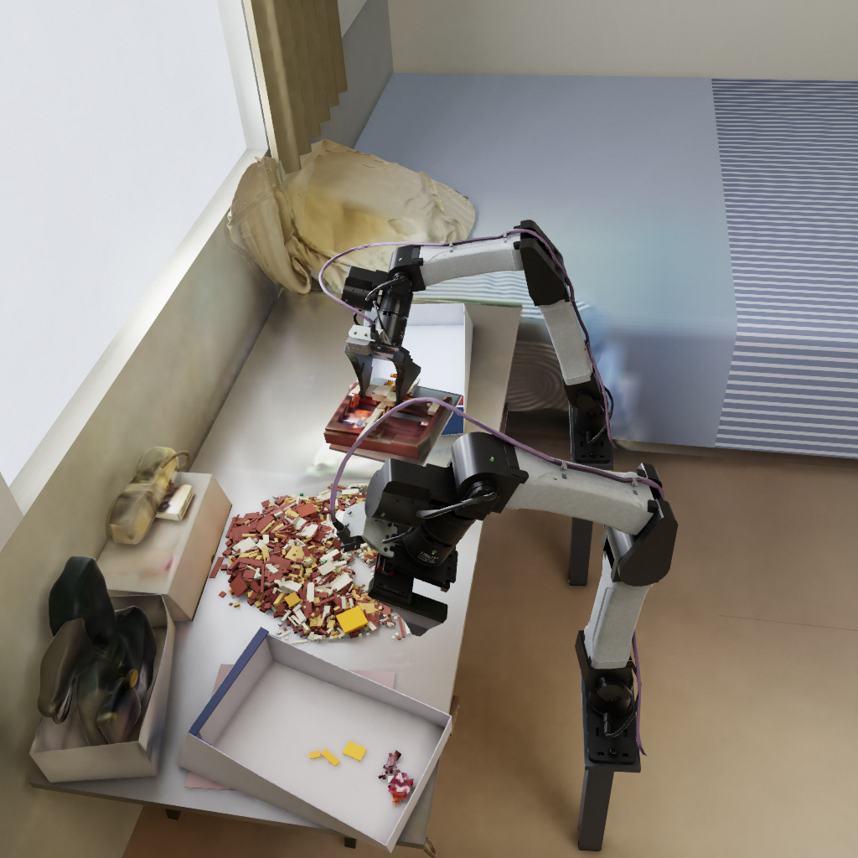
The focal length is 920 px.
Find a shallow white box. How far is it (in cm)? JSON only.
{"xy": [273, 698], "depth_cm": 145.2}
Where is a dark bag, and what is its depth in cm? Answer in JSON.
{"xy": [120, 627], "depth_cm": 143.6}
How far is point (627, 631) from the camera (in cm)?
124.4
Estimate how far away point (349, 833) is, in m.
1.272
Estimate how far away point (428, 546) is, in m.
1.090
